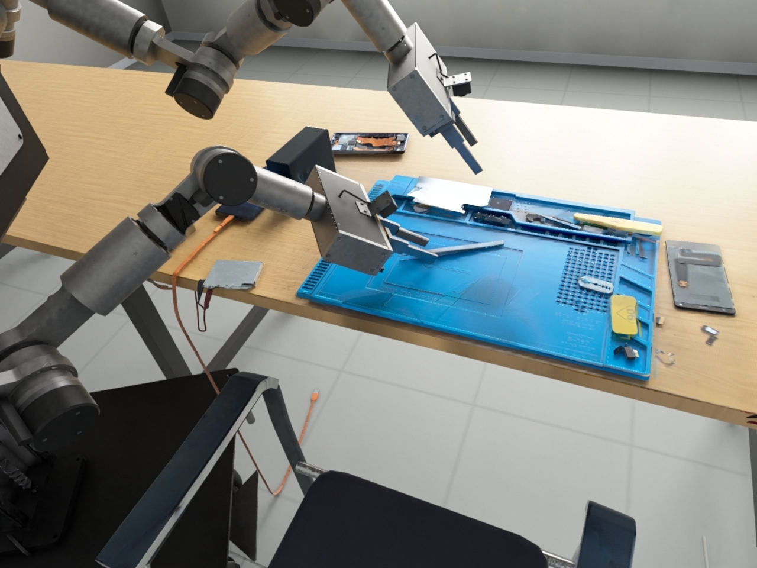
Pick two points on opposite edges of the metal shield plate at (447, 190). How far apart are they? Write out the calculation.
True size ≈ 12.6 cm
Edge pixels: (412, 189), (487, 202)
Apparent size = √((487 - 412)² + (202 - 189)²) = 76 px
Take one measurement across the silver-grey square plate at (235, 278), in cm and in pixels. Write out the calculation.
True size ≈ 7.8 cm
Edge pixels: (208, 274), (260, 274)
Apparent size = 260 - 208 = 52 px
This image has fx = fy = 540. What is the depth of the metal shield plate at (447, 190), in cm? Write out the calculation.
Depth = focal length × true size / apparent size = 540 × 12.6 / 76 = 89.5 cm
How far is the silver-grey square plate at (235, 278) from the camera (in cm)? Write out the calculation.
Depth = focal length × true size / apparent size = 540 × 7.8 / 52 = 81.0 cm
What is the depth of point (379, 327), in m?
0.70
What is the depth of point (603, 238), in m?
0.76
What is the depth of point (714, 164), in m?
0.89
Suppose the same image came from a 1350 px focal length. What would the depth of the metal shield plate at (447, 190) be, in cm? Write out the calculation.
Depth = focal length × true size / apparent size = 1350 × 12.6 / 76 = 223.8 cm
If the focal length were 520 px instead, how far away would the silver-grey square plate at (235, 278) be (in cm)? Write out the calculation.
Depth = focal length × true size / apparent size = 520 × 7.8 / 52 = 78.0 cm
